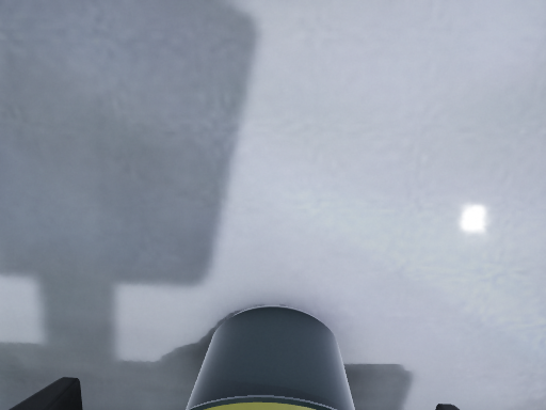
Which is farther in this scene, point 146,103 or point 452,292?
point 452,292

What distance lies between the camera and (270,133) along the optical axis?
0.313 ft

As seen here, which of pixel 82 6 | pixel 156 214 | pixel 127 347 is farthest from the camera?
pixel 127 347

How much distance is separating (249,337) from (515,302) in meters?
0.05

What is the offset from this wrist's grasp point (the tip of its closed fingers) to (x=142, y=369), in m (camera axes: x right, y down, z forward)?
(-0.024, -0.003, 0.021)

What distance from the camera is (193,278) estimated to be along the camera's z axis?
116mm

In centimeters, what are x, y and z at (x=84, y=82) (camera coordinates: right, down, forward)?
(-2.6, -1.7, 9.1)

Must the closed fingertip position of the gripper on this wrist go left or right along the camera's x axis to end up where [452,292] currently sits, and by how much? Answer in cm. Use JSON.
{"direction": "right", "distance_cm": 3.5}

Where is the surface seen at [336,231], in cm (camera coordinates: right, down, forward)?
(1.0, 0.4, 10.7)

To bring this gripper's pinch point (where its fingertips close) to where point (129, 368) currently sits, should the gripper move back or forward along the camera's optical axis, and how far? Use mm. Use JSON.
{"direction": "forward", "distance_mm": 21}

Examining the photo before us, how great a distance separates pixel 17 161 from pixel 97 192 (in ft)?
0.04

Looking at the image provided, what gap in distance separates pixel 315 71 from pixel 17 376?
95 mm

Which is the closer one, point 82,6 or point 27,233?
point 82,6

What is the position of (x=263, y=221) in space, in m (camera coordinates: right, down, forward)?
(-0.001, 0.003, 0.106)

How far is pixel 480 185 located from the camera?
100mm

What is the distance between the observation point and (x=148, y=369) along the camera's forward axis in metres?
0.13

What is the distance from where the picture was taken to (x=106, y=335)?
0.419ft

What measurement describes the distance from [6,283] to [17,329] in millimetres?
13

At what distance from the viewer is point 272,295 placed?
11.8 cm

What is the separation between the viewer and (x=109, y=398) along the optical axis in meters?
0.14

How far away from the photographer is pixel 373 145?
0.10 m

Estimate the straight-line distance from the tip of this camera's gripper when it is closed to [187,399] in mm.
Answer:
32

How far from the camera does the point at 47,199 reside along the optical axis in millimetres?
105

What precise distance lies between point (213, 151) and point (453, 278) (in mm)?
48

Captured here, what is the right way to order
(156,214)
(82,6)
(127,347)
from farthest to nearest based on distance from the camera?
(127,347), (156,214), (82,6)

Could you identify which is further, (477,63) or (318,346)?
(318,346)
